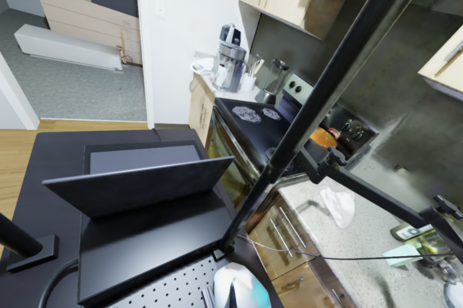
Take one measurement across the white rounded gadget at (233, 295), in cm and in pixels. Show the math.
Real size ≈ 14.5 cm
Edges: (214, 295), (268, 295)
Size in the image = 268 − 214 = 54 px
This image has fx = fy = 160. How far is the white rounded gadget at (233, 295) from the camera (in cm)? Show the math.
Distance from the camera = focal length × real size ÷ size in the image = 160 × 14.5 ÷ 54 = 43.0 cm
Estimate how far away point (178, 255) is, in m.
0.43
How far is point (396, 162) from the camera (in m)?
0.90
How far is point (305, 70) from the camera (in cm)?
129.8
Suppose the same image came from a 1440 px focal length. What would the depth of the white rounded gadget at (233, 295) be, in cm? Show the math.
Distance from the camera = focal length × real size ÷ size in the image = 1440 × 14.5 ÷ 54 = 386.7 cm
